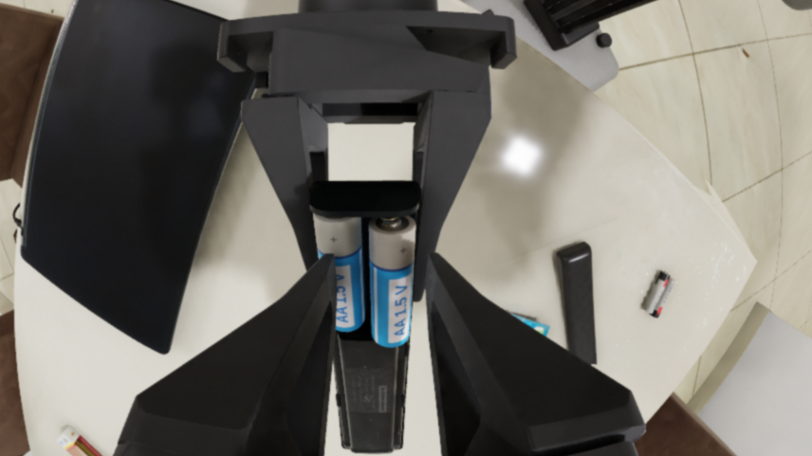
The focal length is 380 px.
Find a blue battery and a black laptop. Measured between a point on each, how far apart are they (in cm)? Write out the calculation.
Blue battery: at (398, 277), depth ≈ 11.5 cm
Black laptop: at (103, 174), depth ≈ 30.2 cm
Offset in the image plane ≈ 27.4 cm
Depth offset = 30.2 − 11.5 = 18.7 cm
Straight-line distance = √(offset in the image plane² + depth offset²) = √(27.4² + 18.7²) = 33.2 cm
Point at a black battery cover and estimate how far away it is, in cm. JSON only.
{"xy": [583, 333], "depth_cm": 35.3}
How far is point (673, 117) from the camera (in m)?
1.079
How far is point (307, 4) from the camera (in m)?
0.124
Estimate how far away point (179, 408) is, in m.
0.042
